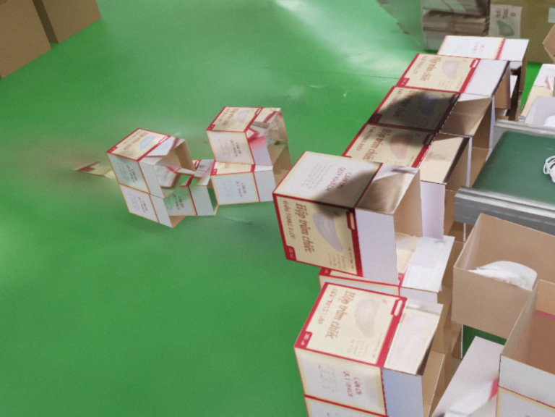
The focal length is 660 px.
Question: What distance separates the point at 359,370 from the camera?
Answer: About 4.6 feet from the camera.

Question: For the log: distance between the box at 430,71 and the point at 287,174?
Answer: The distance is about 2.2 feet.

Question: What's the camera depth reading for the point at 287,174?
Answer: Roughly 5.0 feet from the viewpoint.

Question: Looking at this photo, would you say the box at 430,71 is nearer to the camera than the point at 264,153? Answer yes or no.
Answer: yes

Question: What depth does the camera see the point at 416,298 at?
Answer: Close to 4.9 feet.

